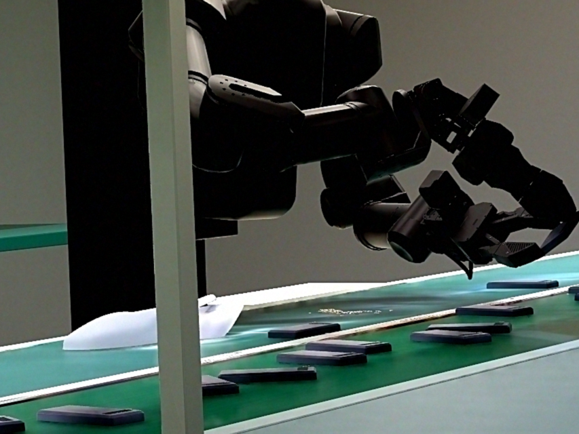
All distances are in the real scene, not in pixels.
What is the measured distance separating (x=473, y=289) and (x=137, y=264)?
58.9 centimetres

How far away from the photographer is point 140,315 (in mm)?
3189

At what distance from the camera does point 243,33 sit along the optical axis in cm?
355.3

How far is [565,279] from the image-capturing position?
409.6cm

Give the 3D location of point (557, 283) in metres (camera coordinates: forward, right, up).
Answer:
(3.916, 0.447, -0.110)

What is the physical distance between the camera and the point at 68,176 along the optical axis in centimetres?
378.6

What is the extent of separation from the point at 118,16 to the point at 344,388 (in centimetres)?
128.9

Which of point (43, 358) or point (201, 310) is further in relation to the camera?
point (201, 310)

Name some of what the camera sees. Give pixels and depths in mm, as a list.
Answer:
- white plastic bag (139,321): 3178 mm

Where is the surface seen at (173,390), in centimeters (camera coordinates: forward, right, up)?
(217.3, -10.7, -16.1)

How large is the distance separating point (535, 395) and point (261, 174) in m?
1.27

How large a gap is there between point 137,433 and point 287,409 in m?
0.20

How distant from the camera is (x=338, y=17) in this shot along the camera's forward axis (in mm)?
3810

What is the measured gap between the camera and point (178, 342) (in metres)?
2.17

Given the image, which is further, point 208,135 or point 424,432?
point 208,135

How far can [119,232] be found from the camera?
3742 mm

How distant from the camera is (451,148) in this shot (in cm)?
343.0

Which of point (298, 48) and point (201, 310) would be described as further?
point (298, 48)
